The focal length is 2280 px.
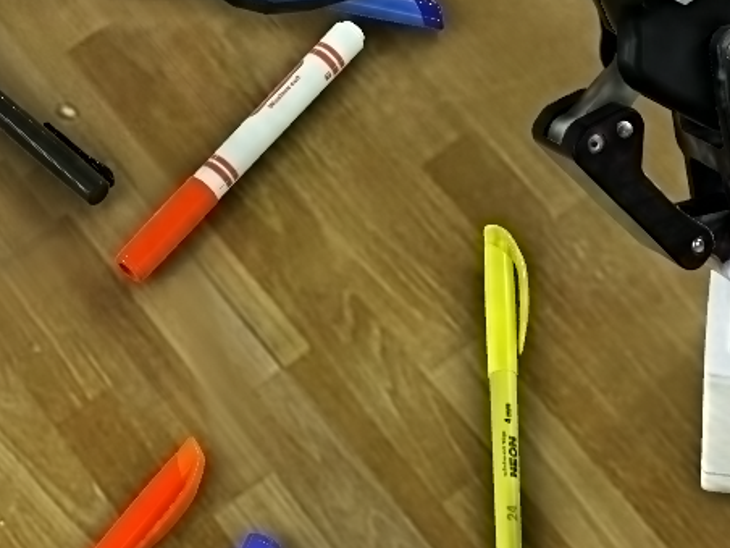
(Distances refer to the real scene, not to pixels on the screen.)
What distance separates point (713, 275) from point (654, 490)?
0.104 m

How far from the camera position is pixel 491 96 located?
911mm

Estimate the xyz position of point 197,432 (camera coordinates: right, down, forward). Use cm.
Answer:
(-6.2, 5.9, 85.5)

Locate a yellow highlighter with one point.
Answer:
(503, 445)

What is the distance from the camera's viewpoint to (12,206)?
2.994 feet

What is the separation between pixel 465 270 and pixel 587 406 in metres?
0.074

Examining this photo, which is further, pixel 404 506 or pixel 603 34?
pixel 404 506

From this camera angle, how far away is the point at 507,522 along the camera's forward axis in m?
0.811

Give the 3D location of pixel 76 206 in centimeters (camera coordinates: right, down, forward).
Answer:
(-11.4, -2.7, 90.9)

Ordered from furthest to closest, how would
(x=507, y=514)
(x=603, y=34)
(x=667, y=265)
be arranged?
(x=667, y=265) → (x=507, y=514) → (x=603, y=34)

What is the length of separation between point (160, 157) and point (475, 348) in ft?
0.508

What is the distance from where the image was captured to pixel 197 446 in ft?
2.755

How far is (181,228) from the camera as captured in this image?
885 mm

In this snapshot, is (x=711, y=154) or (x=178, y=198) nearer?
(x=711, y=154)

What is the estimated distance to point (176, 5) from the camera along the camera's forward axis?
0.950 meters

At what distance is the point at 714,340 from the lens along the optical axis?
2.431 feet

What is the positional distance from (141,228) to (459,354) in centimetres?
13.9

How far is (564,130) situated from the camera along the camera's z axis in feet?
2.096
